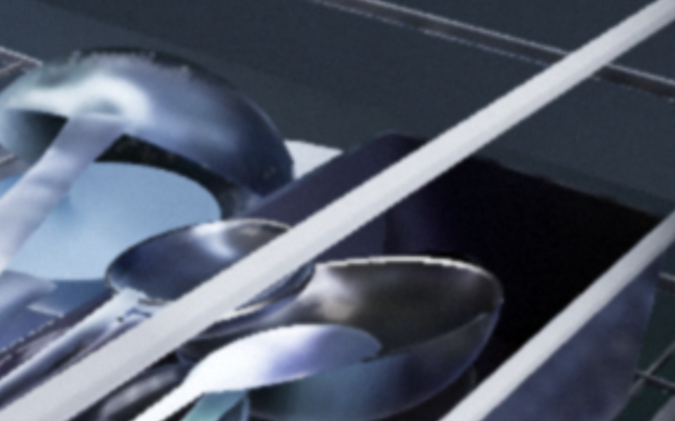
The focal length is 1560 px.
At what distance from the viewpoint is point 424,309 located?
1.225 ft

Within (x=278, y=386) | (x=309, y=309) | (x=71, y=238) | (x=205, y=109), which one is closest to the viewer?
(x=278, y=386)

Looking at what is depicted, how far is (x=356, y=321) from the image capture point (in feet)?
1.245

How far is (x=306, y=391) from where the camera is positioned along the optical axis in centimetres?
31.7

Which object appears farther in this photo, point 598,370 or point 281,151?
point 281,151

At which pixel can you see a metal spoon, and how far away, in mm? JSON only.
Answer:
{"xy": [342, 349], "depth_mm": 303}

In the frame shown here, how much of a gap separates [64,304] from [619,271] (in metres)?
0.152

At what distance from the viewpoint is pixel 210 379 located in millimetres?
293

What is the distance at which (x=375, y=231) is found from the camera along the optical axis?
453 mm

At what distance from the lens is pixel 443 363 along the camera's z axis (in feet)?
1.060

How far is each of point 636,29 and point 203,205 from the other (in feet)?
0.591

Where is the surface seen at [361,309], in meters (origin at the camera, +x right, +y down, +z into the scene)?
(0.006, 0.024, 0.381)

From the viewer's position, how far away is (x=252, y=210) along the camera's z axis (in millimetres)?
395

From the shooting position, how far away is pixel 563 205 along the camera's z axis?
16.57 inches

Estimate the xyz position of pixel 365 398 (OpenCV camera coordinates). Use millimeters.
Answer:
(6, 38, 320)

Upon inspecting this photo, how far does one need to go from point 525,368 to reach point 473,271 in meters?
0.045

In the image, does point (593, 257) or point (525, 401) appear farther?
point (593, 257)

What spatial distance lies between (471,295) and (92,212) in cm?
15.9
